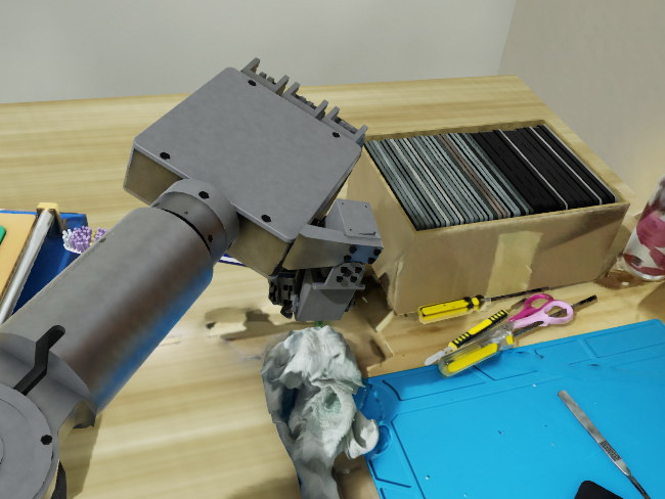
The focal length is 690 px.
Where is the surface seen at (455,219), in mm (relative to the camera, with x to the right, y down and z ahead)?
(114, -28, 637)

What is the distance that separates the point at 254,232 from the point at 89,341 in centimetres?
11.2

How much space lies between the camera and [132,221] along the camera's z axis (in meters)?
0.31

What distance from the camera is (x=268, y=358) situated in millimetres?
605

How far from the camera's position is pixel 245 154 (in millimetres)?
371

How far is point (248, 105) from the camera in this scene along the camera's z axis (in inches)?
15.74

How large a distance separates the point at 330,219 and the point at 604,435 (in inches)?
14.40

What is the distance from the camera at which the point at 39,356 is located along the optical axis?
258 millimetres

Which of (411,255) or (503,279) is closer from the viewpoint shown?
(411,255)

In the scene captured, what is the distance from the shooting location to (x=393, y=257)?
0.67m

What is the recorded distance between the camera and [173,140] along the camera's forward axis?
35.7 cm

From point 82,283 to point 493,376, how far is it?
17.41 inches

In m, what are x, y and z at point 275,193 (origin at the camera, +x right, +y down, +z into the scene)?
(-0.029, -0.029, 0.360)

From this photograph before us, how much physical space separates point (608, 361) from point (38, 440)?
1.809ft

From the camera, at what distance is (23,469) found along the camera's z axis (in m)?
0.23

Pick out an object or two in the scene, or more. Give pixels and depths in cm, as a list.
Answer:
- grey rag [318, 369]: 58.3 cm

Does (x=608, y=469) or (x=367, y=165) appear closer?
(x=608, y=469)

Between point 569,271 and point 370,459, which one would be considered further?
point 569,271
